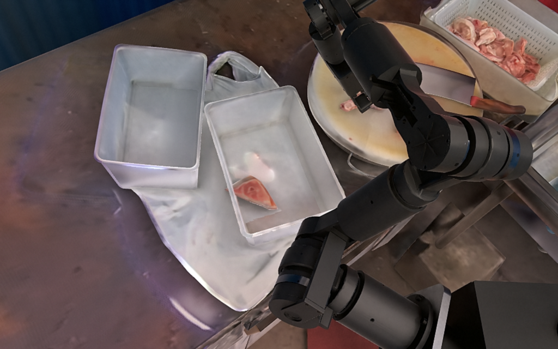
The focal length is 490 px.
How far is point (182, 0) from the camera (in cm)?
135.0
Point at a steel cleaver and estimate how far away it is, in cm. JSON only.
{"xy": [457, 86], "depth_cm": 116.8}
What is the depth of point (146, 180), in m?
1.02
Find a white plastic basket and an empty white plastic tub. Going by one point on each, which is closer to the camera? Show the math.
White plastic basket: pixel (504, 4), depth ≈ 138.2 cm
Empty white plastic tub: pixel (165, 111), depth ≈ 116.7 cm
Comparison: 116.7 < 138.2
Closer: empty white plastic tub
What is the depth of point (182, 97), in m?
1.19
